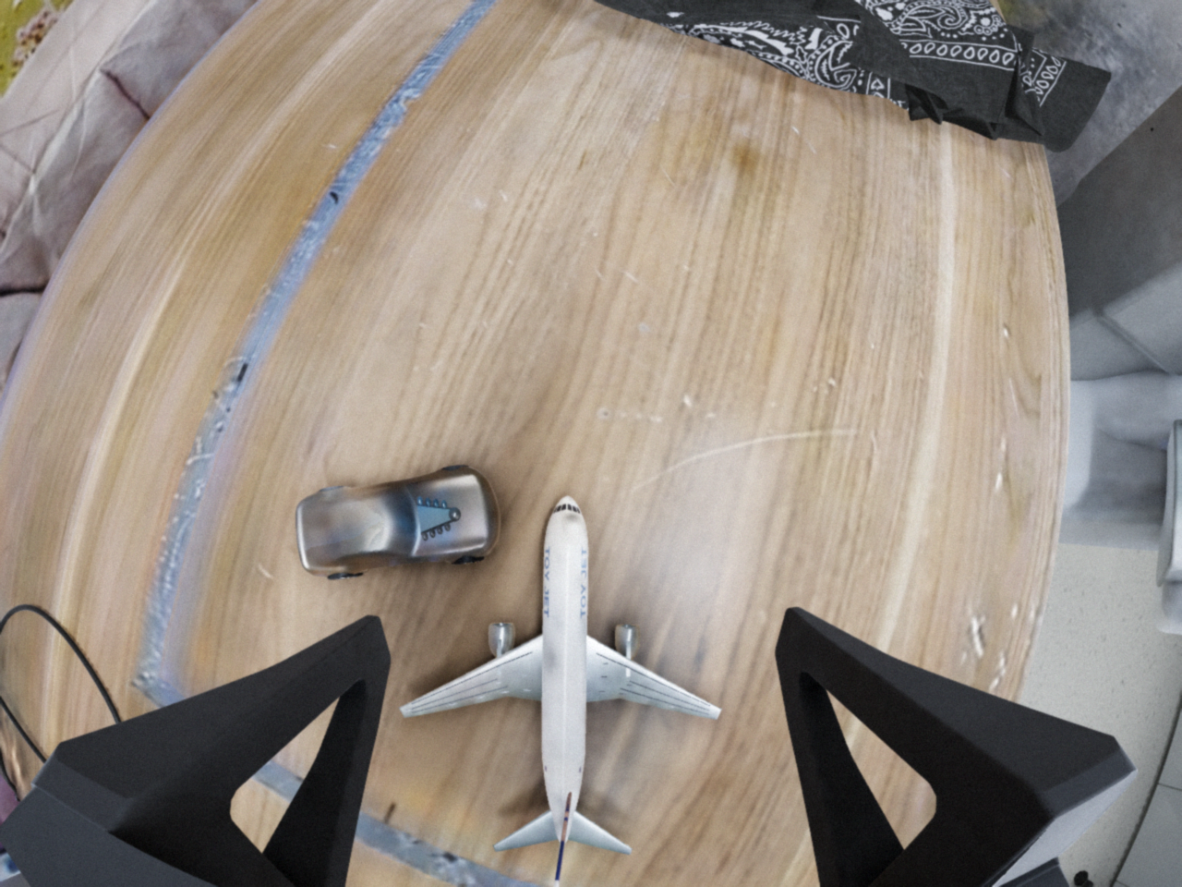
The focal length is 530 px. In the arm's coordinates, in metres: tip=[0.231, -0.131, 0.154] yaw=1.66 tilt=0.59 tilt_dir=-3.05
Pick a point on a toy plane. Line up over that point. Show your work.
Toy plane: pixel (546, 673)
Where the gripper would land: (584, 603)
Offset right in the picture: about -0.014 m
Offset up in the picture: about -0.027 m
Picture right, in the arm's axes = (cos(yaw), sin(yaw)) = (cos(1.66), sin(1.66)) = (-0.089, 0.996)
Picture up, in the arm's axes = (-sin(yaw), cos(yaw)) = (-0.996, -0.089)
Move = offset right * picture right + offset up * picture up = -0.014 * (-0.089, 0.996) + (-0.027) * (-0.996, -0.089) = (0.028, -0.012) m
New position = tip + move = (0.231, -0.131) + (0.028, -0.012) = (0.259, -0.143) m
Distance to move = sqrt(0.028^2 + (-0.012)^2) = 0.030 m
Already lined up (within 0.02 m)? 0.030 >= 0.02, so no
